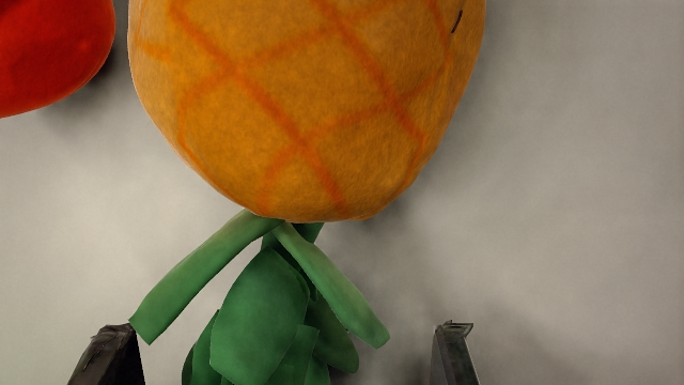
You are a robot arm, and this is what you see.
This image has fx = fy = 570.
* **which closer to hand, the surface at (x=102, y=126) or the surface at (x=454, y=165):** the surface at (x=454, y=165)
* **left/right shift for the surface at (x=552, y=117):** right 2.8 in
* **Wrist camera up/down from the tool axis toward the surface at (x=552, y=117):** up
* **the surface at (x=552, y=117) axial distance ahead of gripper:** 1.1 in
